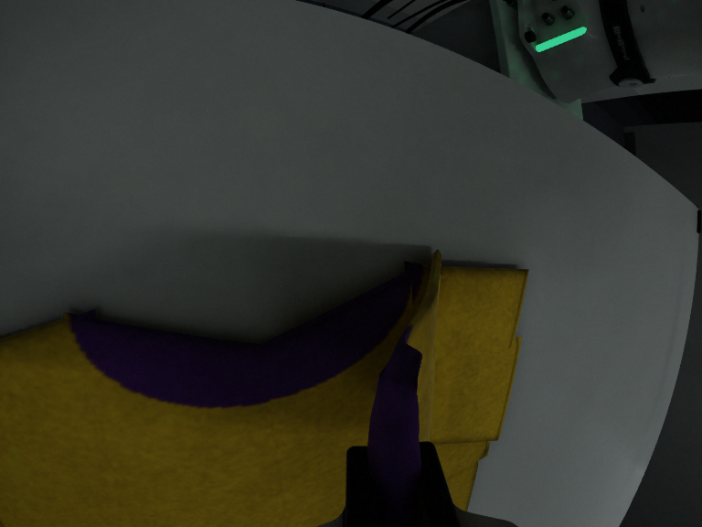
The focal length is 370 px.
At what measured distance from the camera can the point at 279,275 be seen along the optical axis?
139 mm

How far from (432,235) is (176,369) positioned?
12.8 cm

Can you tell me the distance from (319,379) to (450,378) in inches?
2.90

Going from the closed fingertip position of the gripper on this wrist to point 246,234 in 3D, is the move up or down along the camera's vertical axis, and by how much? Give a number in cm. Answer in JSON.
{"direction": "up", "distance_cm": 6.5}

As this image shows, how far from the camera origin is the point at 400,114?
158 mm

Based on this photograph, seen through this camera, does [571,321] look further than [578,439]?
No

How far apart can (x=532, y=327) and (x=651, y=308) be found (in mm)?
378

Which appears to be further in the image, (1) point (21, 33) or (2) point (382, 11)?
(2) point (382, 11)

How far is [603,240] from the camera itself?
0.284 meters

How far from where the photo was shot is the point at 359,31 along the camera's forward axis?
0.468 feet

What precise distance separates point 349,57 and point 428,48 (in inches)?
1.93

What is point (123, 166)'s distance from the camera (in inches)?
4.16

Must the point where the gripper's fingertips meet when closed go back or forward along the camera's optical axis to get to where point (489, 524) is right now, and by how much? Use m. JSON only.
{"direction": "back", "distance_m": 0.030}

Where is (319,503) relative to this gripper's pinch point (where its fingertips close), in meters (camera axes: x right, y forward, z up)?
(-0.026, 0.069, -0.065)

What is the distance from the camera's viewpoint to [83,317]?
0.100m

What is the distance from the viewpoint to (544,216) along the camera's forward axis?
22.4cm

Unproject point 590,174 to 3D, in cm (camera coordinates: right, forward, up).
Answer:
(20.6, 26.0, 7.6)

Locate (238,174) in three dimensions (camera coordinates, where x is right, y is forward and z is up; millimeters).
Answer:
(-41, 126, 33)

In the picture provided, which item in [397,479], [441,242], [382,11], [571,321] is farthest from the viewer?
[382,11]

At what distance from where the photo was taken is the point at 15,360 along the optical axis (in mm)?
86

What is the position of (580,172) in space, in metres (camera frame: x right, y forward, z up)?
(0.186, 0.250, 0.074)

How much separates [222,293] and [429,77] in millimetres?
140

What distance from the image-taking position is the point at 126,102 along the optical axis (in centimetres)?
10.2

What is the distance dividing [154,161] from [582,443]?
0.480 m

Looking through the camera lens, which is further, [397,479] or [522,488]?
[522,488]

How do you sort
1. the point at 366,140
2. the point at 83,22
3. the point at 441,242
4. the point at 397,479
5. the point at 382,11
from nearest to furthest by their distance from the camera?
the point at 397,479 → the point at 83,22 → the point at 366,140 → the point at 441,242 → the point at 382,11

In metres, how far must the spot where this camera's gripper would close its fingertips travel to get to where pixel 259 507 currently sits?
0.094
